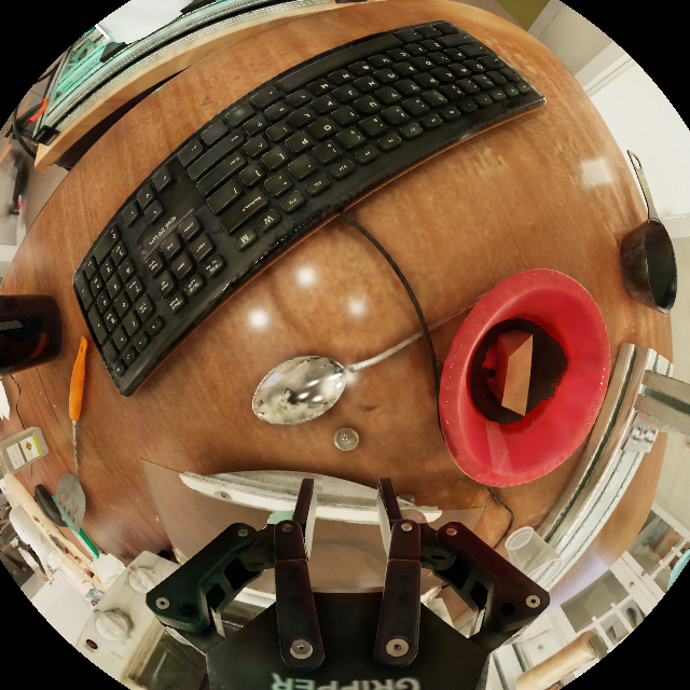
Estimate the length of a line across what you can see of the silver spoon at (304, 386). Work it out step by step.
Real span ≈ 6.8 cm
Edges: (254, 412), (342, 368)
Apparent span = √((342 - 254)² + (412 - 368)²) = 98 px
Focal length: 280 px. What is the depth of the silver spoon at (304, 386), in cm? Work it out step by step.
Depth = focal length · real span / apparent span = 280 · 6.8 / 98 = 19.4 cm
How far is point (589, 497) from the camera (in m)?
0.170
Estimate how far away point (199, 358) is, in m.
0.195
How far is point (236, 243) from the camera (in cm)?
15.8
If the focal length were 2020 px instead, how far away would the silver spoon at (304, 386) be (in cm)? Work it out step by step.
Depth = focal length · real span / apparent span = 2020 · 6.8 / 98 = 140.2 cm
